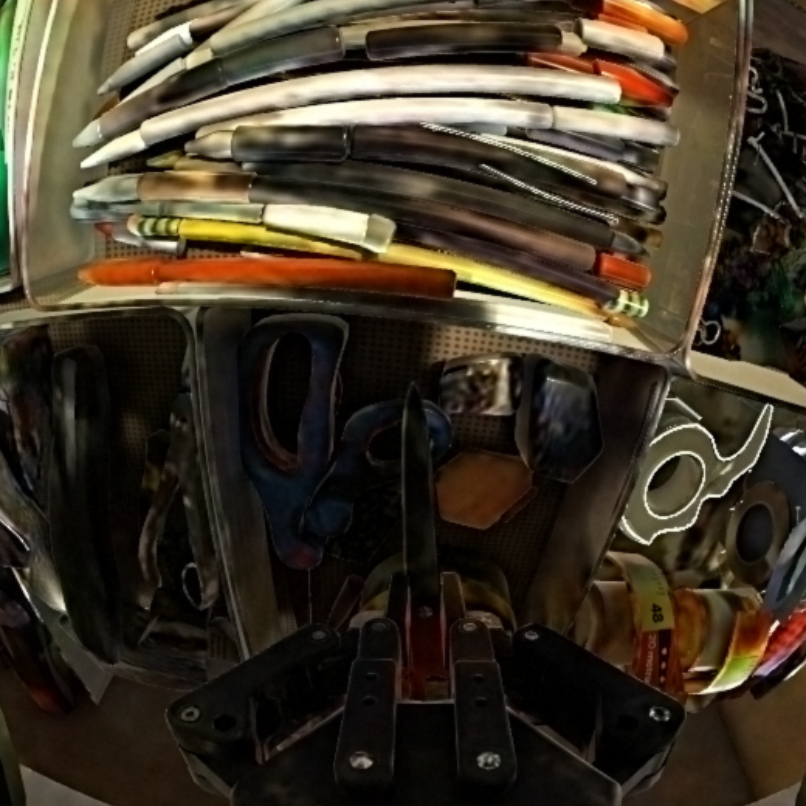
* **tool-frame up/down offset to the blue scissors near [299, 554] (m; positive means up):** 0.007
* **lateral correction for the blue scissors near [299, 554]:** left
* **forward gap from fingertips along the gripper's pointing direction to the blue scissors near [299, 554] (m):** 0.021
